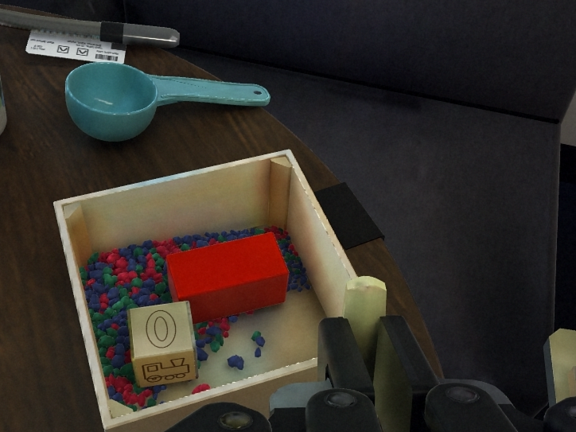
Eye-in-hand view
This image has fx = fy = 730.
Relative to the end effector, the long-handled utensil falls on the left.
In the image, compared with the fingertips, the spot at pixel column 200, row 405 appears lower.
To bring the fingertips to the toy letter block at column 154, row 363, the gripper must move 2.8in left, 3.3in down and 6.5in forward.
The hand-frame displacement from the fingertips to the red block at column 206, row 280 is 1.8in left, 2.1in down and 7.8in forward.
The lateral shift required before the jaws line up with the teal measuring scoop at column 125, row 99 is 4.3in left.
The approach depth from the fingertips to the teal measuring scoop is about 14.3in.
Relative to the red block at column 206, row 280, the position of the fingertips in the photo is lower.
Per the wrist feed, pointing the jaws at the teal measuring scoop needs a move up.
